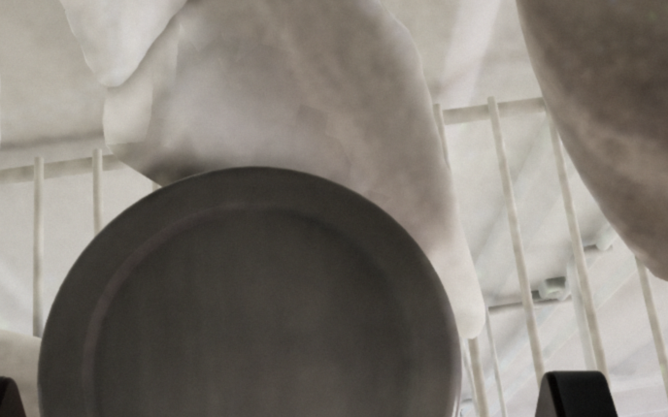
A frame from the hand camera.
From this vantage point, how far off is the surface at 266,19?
0.120 m.

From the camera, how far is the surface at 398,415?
0.100 m.

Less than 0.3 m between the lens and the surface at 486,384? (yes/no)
No.

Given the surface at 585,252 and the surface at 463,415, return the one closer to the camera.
The surface at 585,252.

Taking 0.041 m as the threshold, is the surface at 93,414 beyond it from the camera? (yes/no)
Yes.

